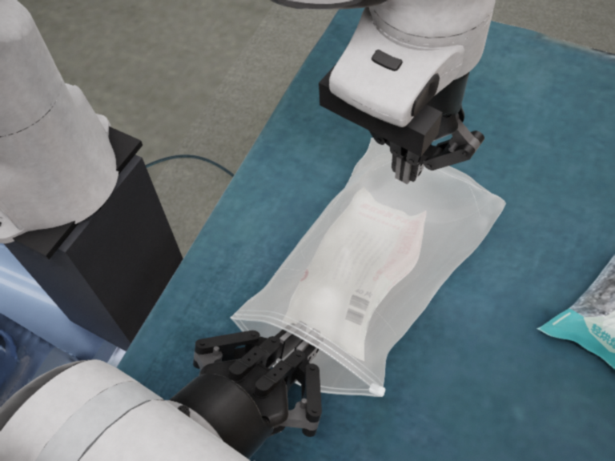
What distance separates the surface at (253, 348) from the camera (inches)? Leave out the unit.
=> 22.4
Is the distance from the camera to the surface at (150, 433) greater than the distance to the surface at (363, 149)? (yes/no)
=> No.
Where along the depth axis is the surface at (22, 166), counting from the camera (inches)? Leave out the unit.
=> 25.1
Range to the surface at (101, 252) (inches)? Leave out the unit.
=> 30.2
